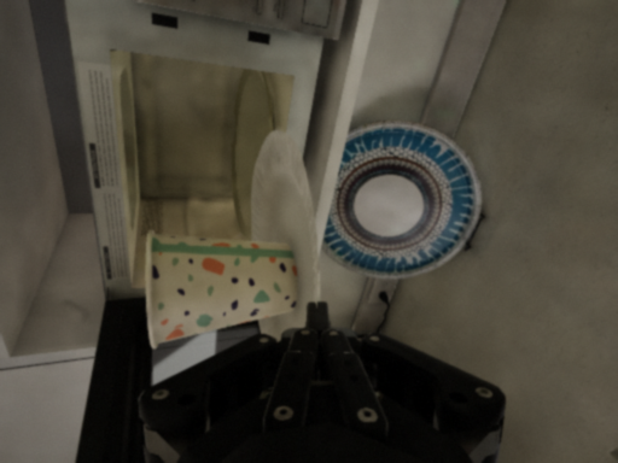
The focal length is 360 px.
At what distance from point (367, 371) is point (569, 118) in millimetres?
750

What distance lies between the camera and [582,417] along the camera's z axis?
2.183ft

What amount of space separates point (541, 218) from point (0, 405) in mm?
961

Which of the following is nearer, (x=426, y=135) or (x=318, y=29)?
(x=318, y=29)

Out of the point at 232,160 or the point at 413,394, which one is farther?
the point at 232,160

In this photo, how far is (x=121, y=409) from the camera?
364 mm

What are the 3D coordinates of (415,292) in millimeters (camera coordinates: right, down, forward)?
(329, 188, 1106)

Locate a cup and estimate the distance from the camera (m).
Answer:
(179,265), 0.252 m

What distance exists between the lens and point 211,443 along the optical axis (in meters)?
0.105

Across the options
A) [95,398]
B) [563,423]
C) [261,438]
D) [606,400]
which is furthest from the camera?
[563,423]

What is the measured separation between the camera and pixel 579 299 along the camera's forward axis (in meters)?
0.665

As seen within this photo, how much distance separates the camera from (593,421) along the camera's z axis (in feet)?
2.127

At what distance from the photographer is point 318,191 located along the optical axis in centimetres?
48.7

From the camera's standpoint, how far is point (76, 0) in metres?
0.328

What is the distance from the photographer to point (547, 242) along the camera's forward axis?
2.361 feet

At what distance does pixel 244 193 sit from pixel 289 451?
627 mm

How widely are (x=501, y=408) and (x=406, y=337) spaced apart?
1.104 m

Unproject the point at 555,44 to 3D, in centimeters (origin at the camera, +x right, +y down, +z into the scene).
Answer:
(47.8, -36.3, 69.6)
